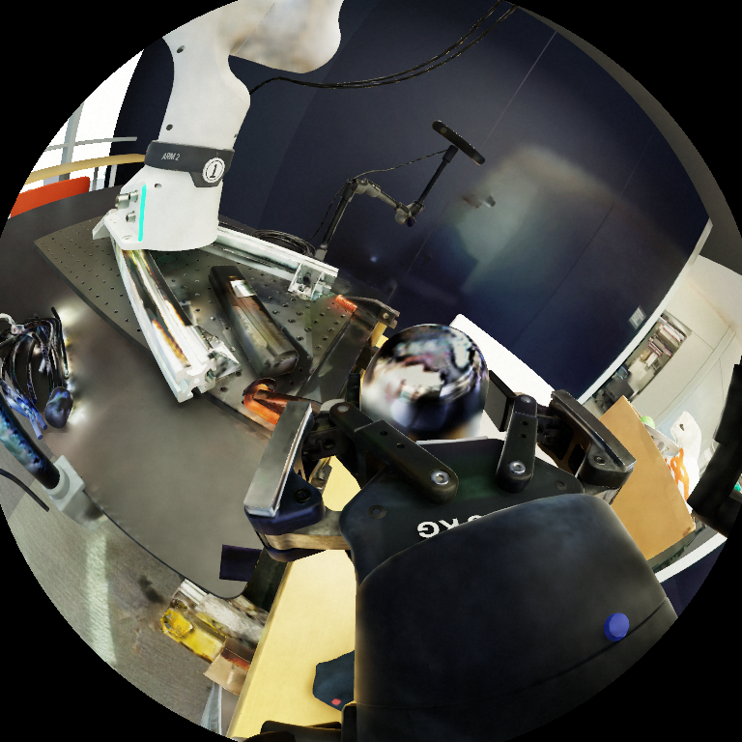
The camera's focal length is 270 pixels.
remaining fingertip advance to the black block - 0.093 metres.
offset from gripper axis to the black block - 0.148 metres left, 0.005 metres up.
